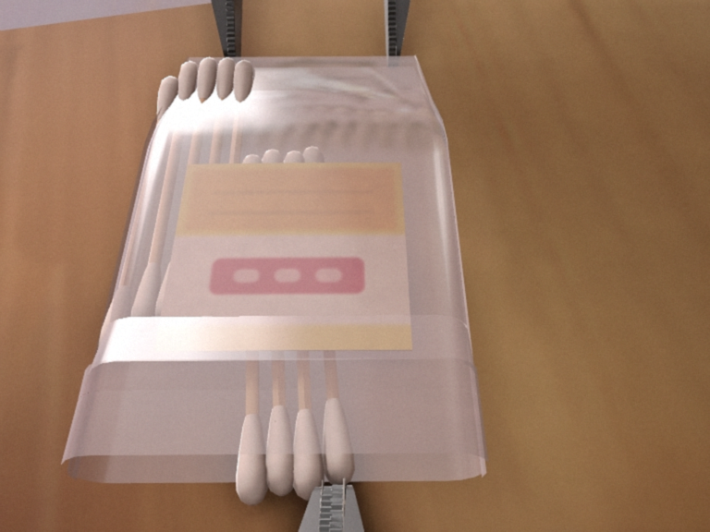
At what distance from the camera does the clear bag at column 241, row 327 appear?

11.4 centimeters

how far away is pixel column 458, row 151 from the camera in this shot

15.0 centimeters

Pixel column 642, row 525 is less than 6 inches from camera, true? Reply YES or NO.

YES

